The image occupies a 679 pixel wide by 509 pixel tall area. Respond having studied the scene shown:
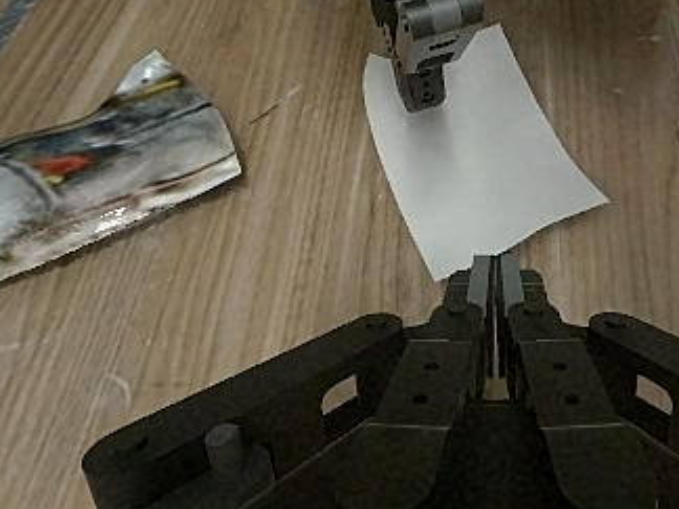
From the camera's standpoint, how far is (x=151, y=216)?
0.298 m

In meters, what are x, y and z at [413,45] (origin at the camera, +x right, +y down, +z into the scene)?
(0.029, -0.069, 0.160)

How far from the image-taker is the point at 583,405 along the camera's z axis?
6.7 centimetres

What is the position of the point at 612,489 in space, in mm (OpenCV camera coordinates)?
(32, 27, 50)

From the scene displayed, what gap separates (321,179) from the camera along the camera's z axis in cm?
28.5

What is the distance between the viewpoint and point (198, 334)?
261 millimetres

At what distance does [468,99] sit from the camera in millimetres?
281

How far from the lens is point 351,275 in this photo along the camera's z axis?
252 millimetres

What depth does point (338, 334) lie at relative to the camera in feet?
0.367

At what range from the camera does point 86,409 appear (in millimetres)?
259

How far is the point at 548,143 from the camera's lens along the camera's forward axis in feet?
0.822
